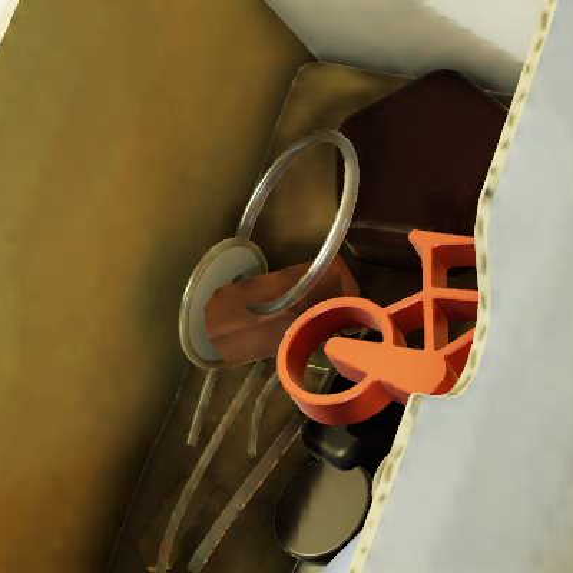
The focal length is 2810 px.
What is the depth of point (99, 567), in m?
0.459
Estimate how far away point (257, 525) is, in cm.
44.5
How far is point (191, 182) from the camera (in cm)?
46.2
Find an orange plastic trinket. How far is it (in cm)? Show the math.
Position in the image: (377, 383)
Edge pixels: (301, 409), (458, 289)
Span in the image = √((458 − 301)² + (409 − 289)²) = 198 px
Real span ≈ 3.0 cm
Depth = focal length × real span / span in the image = 2810 × 3.0 / 198 = 42.6 cm
